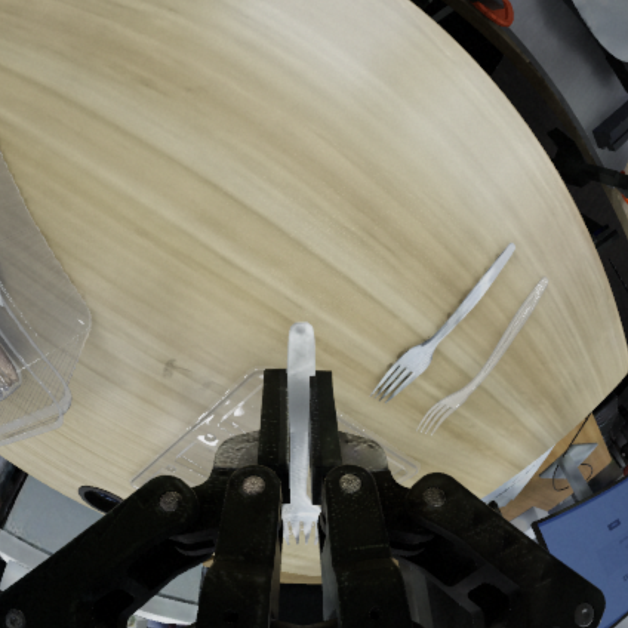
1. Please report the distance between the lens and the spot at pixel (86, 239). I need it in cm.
18.0 centimetres.
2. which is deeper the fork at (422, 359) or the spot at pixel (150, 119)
The fork at (422, 359) is the farther one.
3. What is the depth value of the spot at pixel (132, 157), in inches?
Estimated at 6.3 inches.
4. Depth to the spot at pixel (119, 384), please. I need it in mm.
Somewhere near 242 millimetres.
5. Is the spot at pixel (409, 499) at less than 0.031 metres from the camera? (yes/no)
No.
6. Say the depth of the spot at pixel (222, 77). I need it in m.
Depth: 0.144 metres.
